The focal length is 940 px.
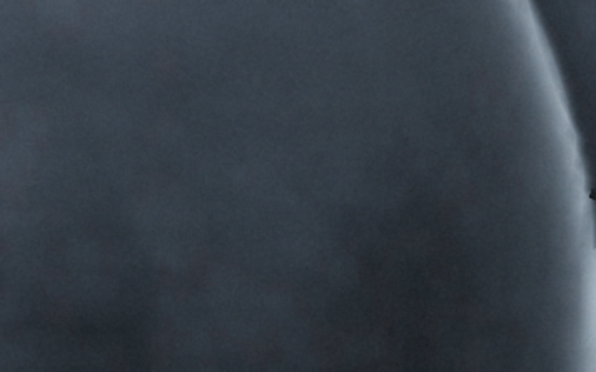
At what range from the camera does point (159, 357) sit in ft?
0.23

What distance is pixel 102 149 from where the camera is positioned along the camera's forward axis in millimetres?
66

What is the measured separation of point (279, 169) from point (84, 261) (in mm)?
16

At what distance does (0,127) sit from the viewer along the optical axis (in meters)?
0.07

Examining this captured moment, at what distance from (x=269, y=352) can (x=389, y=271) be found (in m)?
0.01

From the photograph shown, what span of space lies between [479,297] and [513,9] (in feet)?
0.08

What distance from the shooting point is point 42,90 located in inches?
2.57

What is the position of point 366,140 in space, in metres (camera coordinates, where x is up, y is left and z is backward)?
(0.003, -0.005, -0.070)

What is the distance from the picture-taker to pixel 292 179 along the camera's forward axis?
0.225ft

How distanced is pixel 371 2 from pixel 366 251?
0.061 feet

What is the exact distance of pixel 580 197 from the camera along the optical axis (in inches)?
3.34

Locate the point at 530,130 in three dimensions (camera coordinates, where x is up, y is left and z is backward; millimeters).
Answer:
(4, -19, -78)

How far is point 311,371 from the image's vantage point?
0.234 ft

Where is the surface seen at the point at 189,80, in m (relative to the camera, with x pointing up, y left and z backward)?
(0.007, 0.008, -0.066)

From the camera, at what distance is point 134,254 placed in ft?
0.22

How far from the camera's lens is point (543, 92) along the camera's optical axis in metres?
0.08
